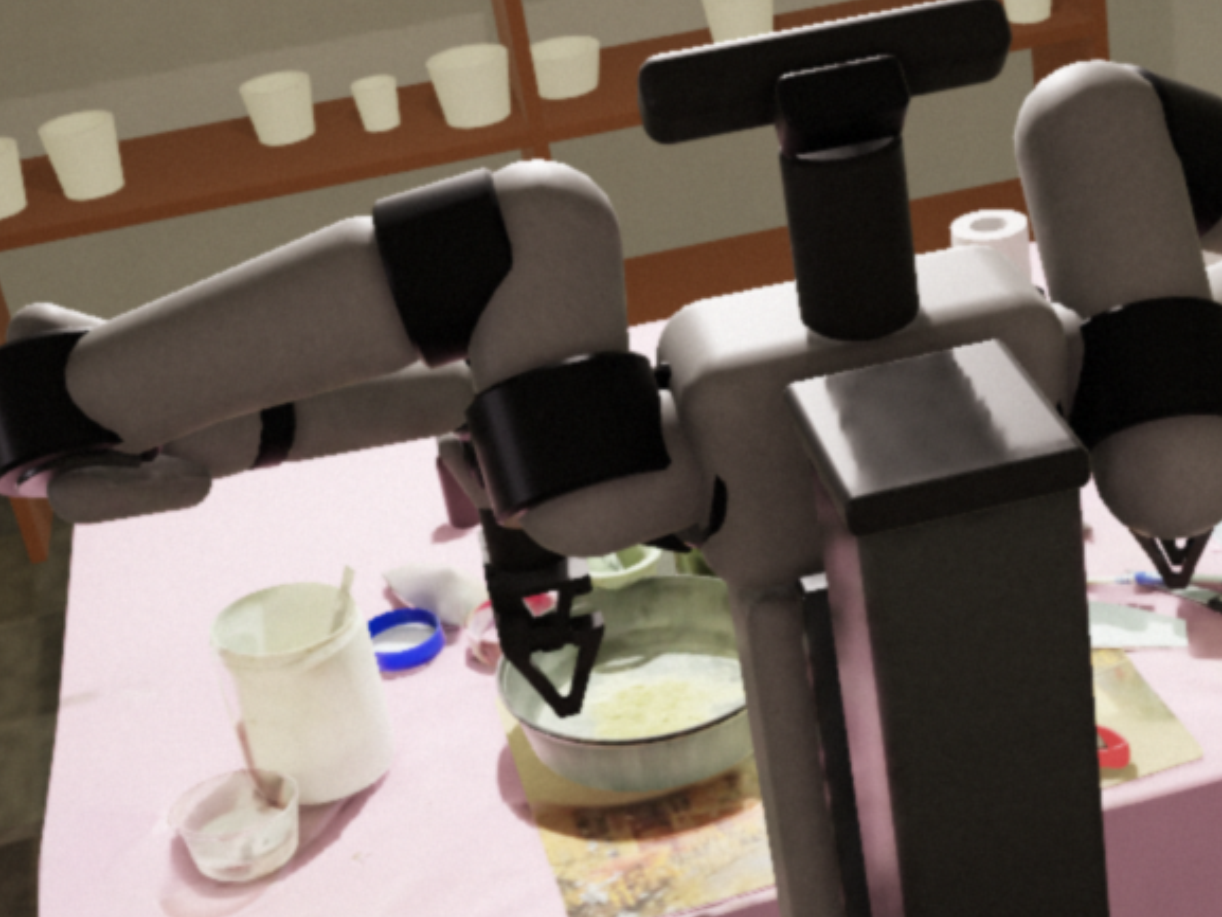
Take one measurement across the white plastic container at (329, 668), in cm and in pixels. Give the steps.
Physical size ~ 17.3 cm
Opposite edges: (276, 586), (328, 800)
Apparent size = sqrt((328 - 276)**2 + (800 - 586)**2) = 220 px
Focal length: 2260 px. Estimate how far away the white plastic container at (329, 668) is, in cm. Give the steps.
Depth = focal length * physical size / apparent size = 2260 * 17.3 / 220 = 177.7 cm
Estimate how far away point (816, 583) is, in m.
1.13
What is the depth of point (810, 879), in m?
1.23
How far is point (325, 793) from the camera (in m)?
1.72
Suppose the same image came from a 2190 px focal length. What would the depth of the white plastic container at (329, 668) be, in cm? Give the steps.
Depth = focal length * physical size / apparent size = 2190 * 17.3 / 220 = 172.2 cm
